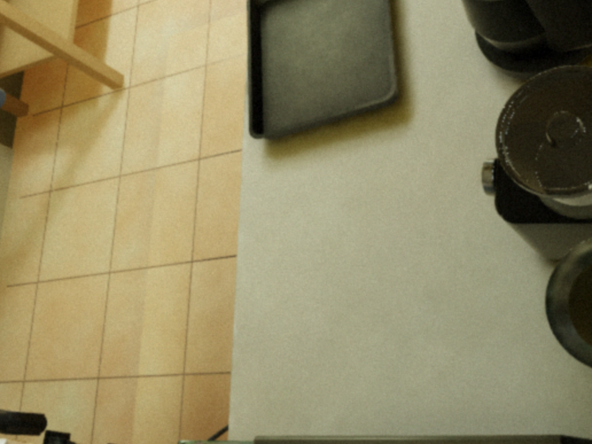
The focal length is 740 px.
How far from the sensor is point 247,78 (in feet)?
4.036

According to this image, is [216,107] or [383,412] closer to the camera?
[383,412]

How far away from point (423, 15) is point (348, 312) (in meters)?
0.449

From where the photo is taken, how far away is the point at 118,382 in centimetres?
241.8

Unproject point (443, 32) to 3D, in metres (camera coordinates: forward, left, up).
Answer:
(1.061, -0.212, 0.272)

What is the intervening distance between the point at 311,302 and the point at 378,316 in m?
0.106

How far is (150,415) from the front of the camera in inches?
91.07

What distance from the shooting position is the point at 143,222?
2.560m

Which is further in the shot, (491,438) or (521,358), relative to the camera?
(521,358)

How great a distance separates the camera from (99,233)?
2.657 metres

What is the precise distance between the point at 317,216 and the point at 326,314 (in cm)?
14.7

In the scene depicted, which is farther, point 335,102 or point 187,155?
point 187,155

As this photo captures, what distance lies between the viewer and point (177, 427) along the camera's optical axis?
7.384 feet

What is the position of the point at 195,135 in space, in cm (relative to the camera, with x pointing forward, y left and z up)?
(254.6, 34.5, 29.5)

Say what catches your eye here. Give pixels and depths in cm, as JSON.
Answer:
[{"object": "baking tray", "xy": [326, 56], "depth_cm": 115.5}]

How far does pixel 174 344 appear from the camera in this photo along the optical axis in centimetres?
234.2

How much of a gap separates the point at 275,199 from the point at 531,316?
0.423 metres

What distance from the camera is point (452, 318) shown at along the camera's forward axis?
3.078ft
